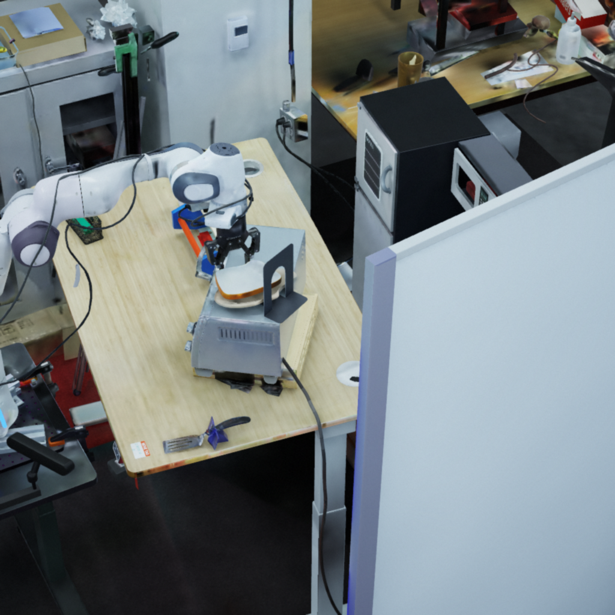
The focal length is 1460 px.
Is the spot at (209,585) nearer than 2 m to the camera or not? Answer in JSON.
=> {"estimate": false}
how far apart the spot at (309,333) and the black bookend at (278,310)
[metres] Answer in JSON.
=> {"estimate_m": 0.27}
For this image, determine the depth of the black bookend at (278,310). [metres] Answer in JSON.
=> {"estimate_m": 3.56}
distance from camera to the spot at (322,356) in metres? Answer in JSON.
=> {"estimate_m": 3.80}
So how far is the spot at (209,585) from the spot at (322,356) in metres? Answer in JSON.
=> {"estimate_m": 1.01}
Tell me how much more distant the spot at (32,38) is than the spot at (99,352). [metres] Answer in JSON.
=> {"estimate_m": 0.86}
